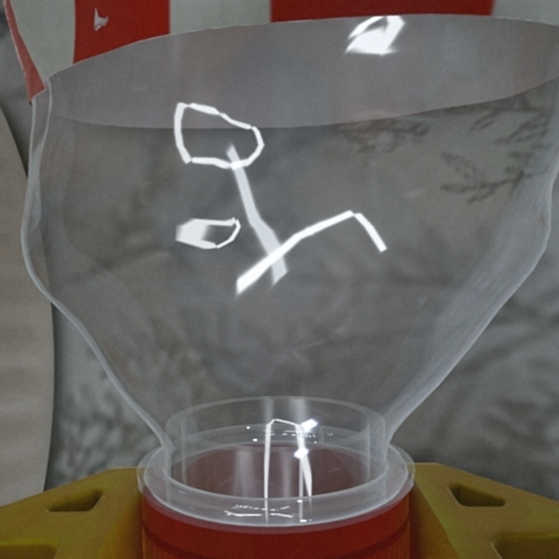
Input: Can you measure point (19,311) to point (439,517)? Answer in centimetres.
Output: Best guess: 7.9 centimetres.
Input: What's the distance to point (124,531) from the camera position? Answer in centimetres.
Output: It's 7.5 centimetres away.
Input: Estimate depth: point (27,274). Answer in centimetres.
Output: Looks like 11.8 centimetres.
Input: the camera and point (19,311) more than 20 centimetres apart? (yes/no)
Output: no
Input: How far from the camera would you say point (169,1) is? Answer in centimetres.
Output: 6.3 centimetres.
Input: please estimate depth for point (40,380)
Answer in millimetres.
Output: Roughly 120 millimetres from the viewpoint.
